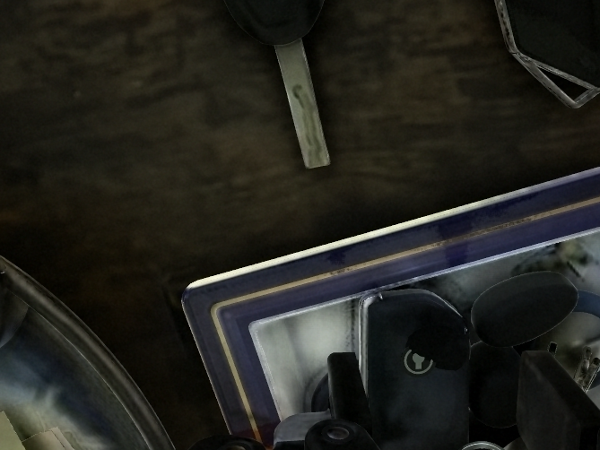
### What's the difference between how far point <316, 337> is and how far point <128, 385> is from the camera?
3 cm

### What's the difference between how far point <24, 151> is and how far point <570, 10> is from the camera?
3 cm

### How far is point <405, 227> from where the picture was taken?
20 cm

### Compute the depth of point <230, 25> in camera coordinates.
21 cm

